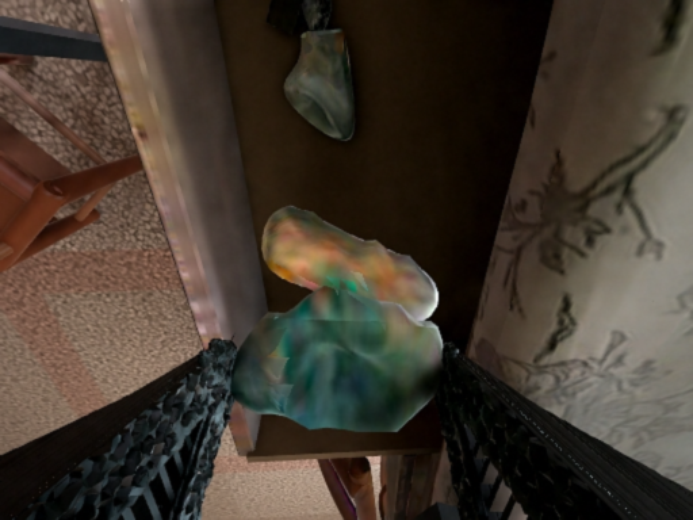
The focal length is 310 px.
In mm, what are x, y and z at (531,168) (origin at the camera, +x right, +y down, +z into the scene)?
(83, -41, 141)

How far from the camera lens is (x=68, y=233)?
0.877 m

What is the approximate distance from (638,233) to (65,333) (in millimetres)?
1680

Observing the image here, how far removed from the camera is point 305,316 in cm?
8.0

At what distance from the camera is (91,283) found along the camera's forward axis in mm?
1126

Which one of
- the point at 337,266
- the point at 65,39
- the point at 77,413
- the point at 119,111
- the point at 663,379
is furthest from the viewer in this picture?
the point at 77,413

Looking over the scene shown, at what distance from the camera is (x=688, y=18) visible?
9.0 cm

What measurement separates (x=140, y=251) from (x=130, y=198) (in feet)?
0.620

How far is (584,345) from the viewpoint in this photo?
149 mm

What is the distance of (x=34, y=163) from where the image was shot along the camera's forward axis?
648mm

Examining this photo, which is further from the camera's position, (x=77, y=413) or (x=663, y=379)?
(x=77, y=413)

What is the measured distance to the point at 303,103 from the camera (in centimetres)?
28.2

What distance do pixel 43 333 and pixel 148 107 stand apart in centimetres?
156.8

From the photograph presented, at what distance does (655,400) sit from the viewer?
6.78 inches

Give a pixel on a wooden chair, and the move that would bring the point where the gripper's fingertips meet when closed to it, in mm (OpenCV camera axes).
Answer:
(23, 202), offset (-651, -147, 536)

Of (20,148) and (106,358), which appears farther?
(106,358)

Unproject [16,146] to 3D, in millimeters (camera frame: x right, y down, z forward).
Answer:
(-672, -230, 638)

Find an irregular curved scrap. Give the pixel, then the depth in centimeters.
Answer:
(330, 92), 27.6 centimeters

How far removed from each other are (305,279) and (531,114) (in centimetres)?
12.6
